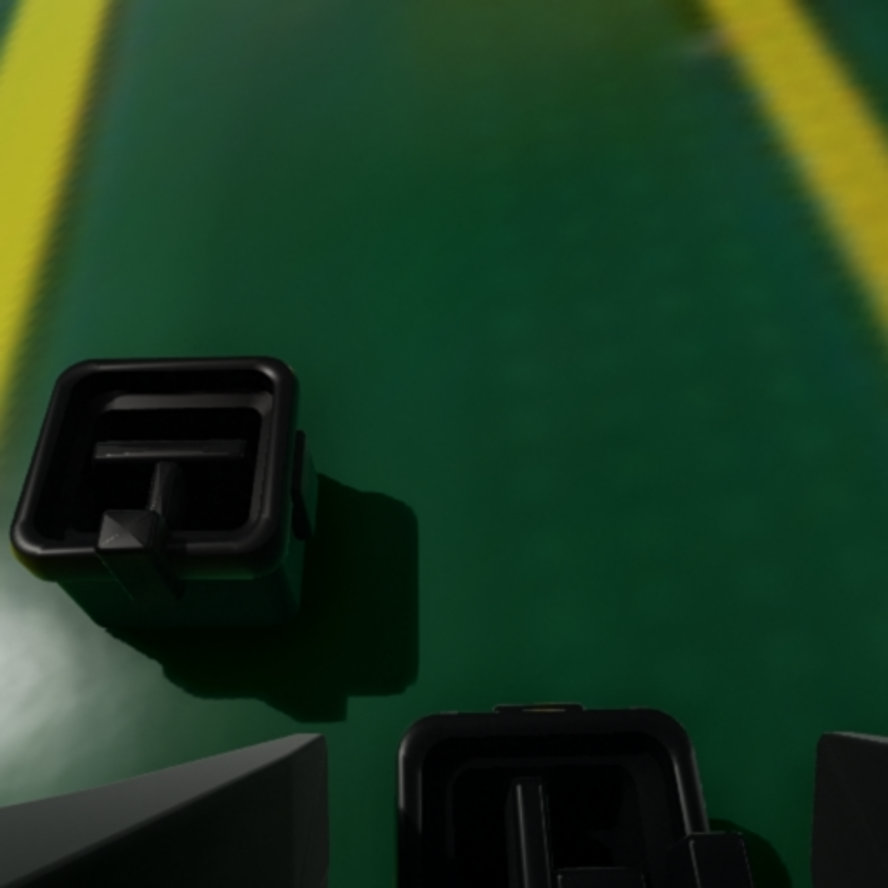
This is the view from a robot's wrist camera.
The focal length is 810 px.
point (167, 498) vs point (502, 807) gripper proximity: Point (502, 807)
the small black open box at pixel (108, 502) along-axis offset from fingertips: 0.03 m
jaw tips to point (75, 460) forward along the tool axis: 0.03 m
